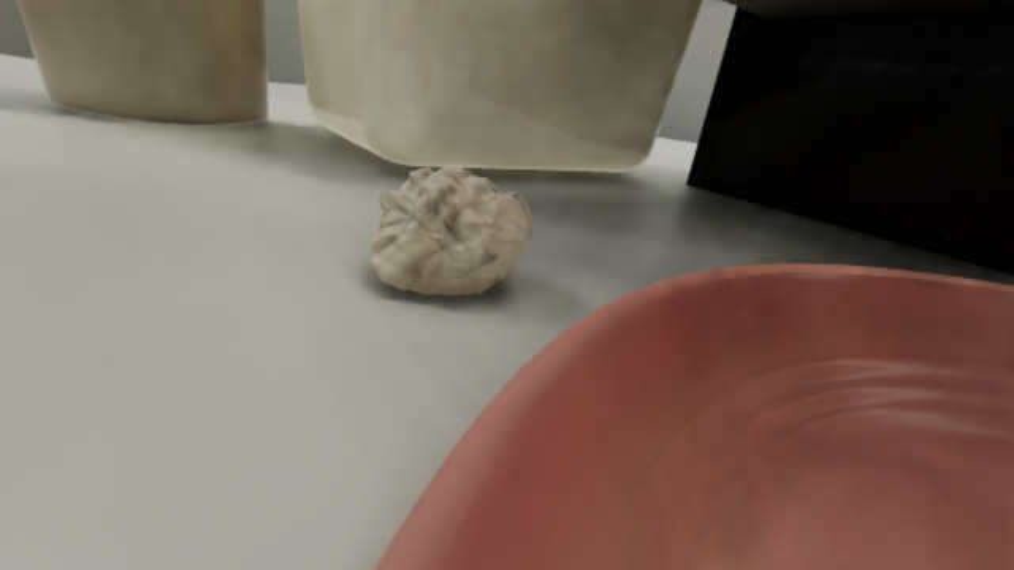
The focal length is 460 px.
The true width of the crumpled paper ball is 37 mm.
